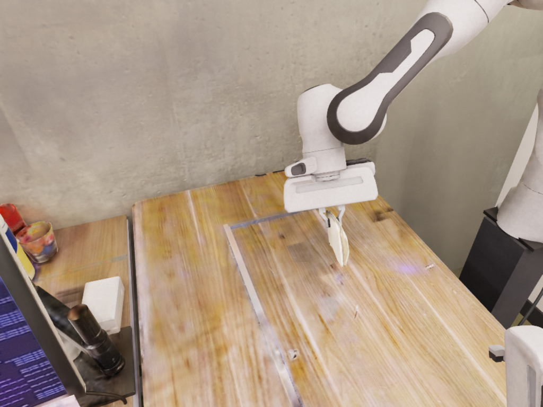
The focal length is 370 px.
the multicoloured cup located at <32, 237> ↔ the spot at pixel <427, 148> distance ... 1.374 meters
estimated depth of the white pouch located at <342, 255> ... 0.703 meters
nearest pick (the multicoloured cup located at <32, 237>, the spot at pixel <107, 293>) ... the spot at pixel <107, 293>
the spot at pixel <427, 148> camera depth ... 1.452 meters
the spot at pixel <422, 181> farther than the spot at pixel <180, 229> by ... 0.480 meters
